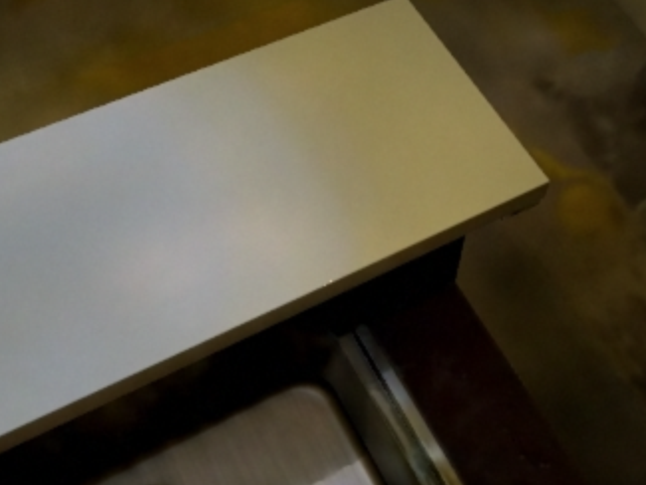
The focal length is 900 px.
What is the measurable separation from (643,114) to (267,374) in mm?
1441

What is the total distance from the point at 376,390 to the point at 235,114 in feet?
1.147

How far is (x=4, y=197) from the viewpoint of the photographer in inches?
34.97

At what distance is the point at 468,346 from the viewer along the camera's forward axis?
1.046m

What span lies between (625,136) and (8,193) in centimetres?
166.8

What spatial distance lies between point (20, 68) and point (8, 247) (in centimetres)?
159.1

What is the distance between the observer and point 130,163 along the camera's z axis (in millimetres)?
907

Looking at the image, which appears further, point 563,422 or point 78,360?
point 563,422

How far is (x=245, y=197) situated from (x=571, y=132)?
4.873 feet

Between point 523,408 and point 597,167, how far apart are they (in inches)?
49.32

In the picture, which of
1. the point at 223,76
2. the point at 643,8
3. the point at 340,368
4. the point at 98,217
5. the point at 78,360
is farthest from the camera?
the point at 643,8

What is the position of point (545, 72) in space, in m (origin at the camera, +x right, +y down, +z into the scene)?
(0.575, -0.439, 2.281)

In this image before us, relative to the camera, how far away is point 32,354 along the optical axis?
802mm

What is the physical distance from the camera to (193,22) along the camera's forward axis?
7.836 feet

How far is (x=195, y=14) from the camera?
2.403 meters

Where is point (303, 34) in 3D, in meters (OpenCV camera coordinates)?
(-0.021, -0.230, 0.994)

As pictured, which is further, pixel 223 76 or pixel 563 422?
pixel 563 422

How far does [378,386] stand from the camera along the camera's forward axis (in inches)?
40.45

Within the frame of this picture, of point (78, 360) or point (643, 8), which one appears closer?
point (78, 360)

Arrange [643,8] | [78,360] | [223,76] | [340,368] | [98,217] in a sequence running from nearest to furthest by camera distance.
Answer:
1. [78,360]
2. [98,217]
3. [223,76]
4. [340,368]
5. [643,8]

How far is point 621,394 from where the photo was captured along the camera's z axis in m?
1.824

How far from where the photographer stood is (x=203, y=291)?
831 millimetres

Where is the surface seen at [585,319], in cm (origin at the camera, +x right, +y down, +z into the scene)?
(57.0, 16.6, 191.5)
